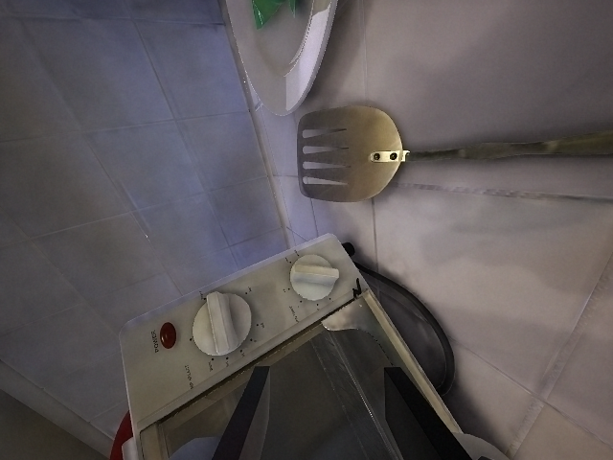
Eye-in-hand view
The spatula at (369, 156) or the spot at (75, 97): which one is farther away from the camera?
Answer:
the spot at (75, 97)
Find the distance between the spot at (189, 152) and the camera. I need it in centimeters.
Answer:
30.1cm
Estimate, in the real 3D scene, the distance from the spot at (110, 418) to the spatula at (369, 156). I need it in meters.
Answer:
0.625m
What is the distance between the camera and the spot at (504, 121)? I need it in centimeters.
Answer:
7.8cm
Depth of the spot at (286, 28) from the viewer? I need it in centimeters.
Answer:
16.2cm
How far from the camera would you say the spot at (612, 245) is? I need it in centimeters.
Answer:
6.6cm
